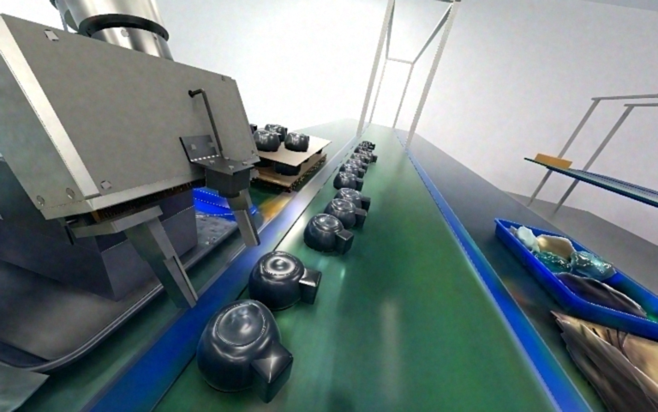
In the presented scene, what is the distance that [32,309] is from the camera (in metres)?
0.23

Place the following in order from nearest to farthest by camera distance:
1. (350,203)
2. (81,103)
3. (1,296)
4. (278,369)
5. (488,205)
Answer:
1. (81,103)
2. (278,369)
3. (1,296)
4. (350,203)
5. (488,205)

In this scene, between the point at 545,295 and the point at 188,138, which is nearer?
the point at 188,138

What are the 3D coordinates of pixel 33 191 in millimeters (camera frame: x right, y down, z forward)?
(-151, -7, 112)

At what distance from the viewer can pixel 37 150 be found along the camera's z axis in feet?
0.33

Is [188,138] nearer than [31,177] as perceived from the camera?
No

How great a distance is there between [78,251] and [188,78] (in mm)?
212

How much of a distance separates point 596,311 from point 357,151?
3.400 ft

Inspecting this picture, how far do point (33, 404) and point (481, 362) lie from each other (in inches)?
17.35

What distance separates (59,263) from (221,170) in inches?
9.86

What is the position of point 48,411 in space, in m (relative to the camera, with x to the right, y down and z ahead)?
(-0.218, 0.159, 0.170)

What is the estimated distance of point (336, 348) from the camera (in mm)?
259

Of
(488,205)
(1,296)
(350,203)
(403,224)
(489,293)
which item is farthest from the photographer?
(488,205)

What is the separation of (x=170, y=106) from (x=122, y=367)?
0.24 metres

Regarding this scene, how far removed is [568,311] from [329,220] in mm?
456

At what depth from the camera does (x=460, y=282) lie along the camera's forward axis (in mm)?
413

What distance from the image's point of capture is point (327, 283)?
346 millimetres

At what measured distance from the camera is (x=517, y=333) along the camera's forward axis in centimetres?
32.5

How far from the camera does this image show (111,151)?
11.5cm

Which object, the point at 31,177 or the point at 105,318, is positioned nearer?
the point at 31,177

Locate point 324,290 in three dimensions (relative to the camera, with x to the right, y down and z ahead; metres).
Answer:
(-0.007, 0.129, 0.333)

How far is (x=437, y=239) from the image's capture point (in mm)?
549

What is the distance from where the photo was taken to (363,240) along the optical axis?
47.7 cm
